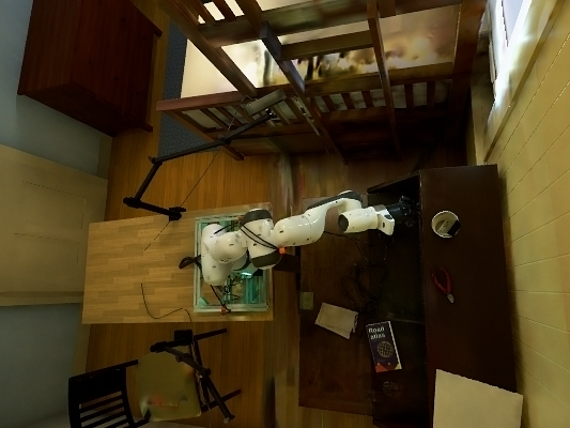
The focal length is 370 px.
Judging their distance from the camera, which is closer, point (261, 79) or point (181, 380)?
point (261, 79)

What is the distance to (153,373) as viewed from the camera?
2.331 metres

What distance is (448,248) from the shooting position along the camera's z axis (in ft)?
4.308

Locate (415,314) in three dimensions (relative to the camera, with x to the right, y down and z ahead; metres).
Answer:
(0.554, 0.424, 1.546)

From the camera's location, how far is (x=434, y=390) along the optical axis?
125.1 centimetres

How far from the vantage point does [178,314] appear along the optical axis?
2.027 metres

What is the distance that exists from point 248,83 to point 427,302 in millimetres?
1270

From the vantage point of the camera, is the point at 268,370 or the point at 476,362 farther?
the point at 268,370

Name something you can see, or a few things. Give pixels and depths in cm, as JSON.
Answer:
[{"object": "folded paper", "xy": [326, 316], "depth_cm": 167.8}, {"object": "chair", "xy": [171, 387], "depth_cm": 226.8}, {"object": "speckled white paper cup", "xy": [438, 220], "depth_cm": 132.3}]

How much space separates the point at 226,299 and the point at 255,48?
54.09 inches

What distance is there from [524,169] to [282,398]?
2.109 m

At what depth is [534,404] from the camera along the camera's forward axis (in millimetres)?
1080

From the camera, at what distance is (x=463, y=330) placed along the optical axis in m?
1.251

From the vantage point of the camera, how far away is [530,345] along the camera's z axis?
107.9 centimetres

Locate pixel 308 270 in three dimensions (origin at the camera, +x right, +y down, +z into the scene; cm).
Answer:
(11.3, 26.7, 175.8)

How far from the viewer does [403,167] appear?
2483 mm

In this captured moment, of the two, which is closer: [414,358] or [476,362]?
[476,362]

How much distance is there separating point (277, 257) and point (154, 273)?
1.114m
